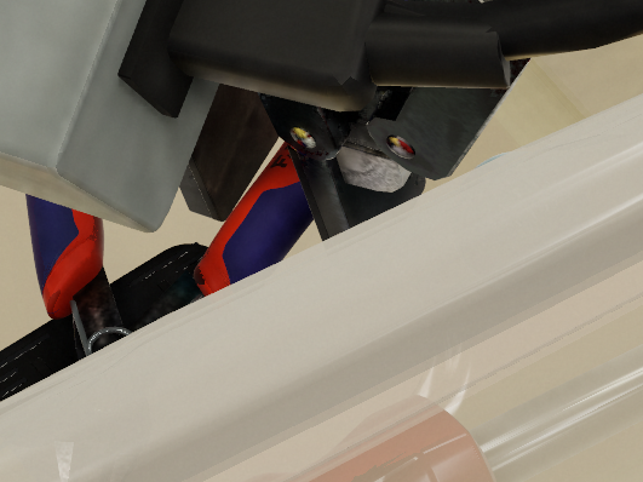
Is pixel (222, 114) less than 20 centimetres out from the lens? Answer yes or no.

no

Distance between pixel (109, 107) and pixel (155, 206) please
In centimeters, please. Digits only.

1.4

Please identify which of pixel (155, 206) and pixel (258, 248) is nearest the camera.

pixel (155, 206)

